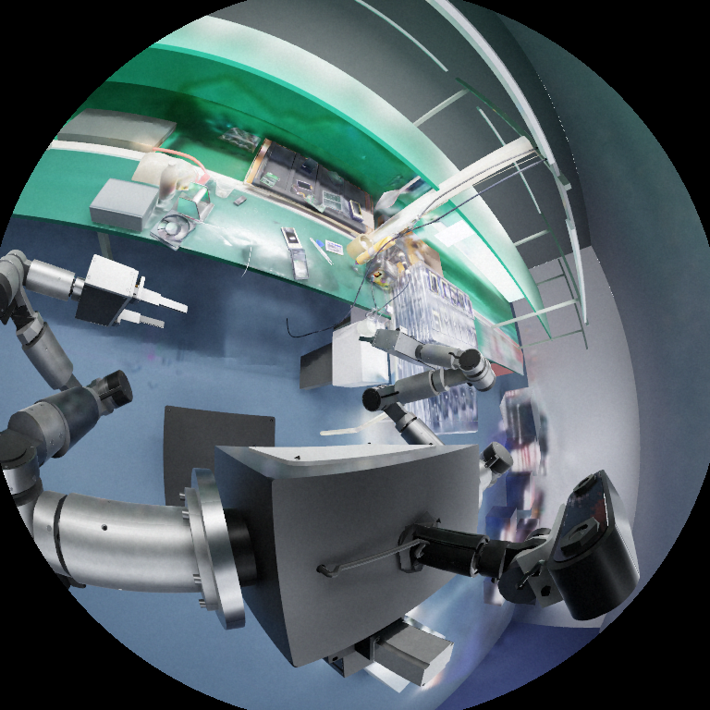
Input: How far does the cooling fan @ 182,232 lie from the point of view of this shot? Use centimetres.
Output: 59.7 centimetres
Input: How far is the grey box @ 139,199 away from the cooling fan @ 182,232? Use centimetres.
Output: 19.0 centimetres
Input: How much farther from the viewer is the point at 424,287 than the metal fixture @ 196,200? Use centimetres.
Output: 44.7 centimetres
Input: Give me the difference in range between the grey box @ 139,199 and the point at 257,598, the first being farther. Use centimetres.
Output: 31.2 centimetres
